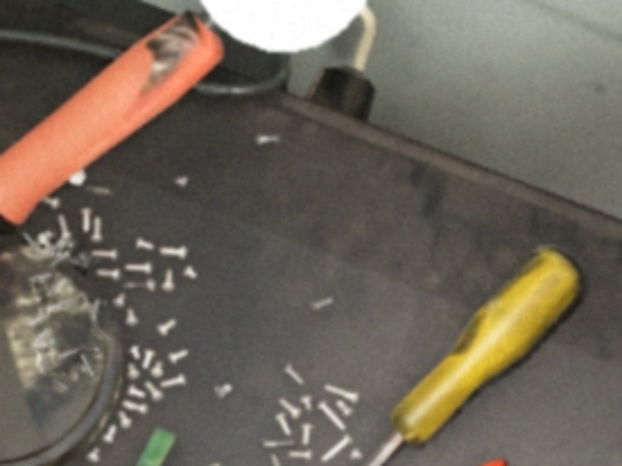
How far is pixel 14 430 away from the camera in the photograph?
1.28m

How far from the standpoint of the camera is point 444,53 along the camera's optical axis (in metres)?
2.13

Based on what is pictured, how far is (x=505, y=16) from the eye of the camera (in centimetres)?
214.1

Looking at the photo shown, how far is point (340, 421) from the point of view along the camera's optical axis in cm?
129.1

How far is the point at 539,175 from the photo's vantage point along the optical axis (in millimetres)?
2099

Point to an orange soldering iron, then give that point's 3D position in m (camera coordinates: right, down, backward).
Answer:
(102,121), at (-0.087, -0.047, -1.254)

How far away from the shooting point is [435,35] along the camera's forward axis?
2.14m

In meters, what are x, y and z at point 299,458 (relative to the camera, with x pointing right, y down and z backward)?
(-0.005, 0.096, -1.287)

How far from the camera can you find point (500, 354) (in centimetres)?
127.6

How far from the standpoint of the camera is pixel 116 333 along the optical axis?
1.30 meters
